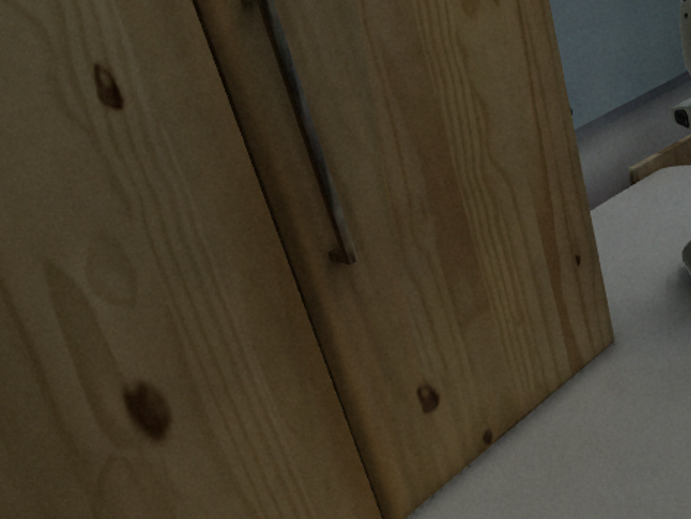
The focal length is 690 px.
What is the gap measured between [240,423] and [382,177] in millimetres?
253

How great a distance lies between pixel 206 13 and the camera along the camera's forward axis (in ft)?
1.76

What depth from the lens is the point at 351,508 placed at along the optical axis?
667 mm

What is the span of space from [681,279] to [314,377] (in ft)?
2.09

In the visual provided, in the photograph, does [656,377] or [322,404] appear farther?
[656,377]

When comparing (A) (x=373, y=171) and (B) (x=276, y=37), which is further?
(A) (x=373, y=171)

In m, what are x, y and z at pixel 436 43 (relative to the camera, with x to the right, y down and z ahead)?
(0.088, -0.209, 0.663)

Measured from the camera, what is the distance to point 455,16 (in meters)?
0.67

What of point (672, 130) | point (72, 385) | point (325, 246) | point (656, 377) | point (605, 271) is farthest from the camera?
point (672, 130)

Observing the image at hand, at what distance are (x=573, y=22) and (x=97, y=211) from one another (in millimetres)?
1091

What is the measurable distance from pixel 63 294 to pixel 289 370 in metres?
0.20

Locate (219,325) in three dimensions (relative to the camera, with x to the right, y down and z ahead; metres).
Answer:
(-0.101, 0.053, 0.569)

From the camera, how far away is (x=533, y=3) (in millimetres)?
732

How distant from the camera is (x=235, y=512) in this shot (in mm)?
598

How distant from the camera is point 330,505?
2.142ft

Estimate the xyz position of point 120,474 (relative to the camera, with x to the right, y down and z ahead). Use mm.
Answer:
(-170, 163, 539)

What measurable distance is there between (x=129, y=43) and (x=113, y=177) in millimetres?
97

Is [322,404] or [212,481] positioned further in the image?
[322,404]

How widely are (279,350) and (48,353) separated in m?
0.18

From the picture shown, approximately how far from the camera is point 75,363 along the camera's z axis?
51.1cm

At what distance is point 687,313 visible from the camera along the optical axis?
89.8cm

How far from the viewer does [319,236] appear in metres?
0.61

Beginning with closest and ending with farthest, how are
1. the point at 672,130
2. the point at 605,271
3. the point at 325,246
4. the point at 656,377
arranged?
the point at 325,246, the point at 656,377, the point at 605,271, the point at 672,130
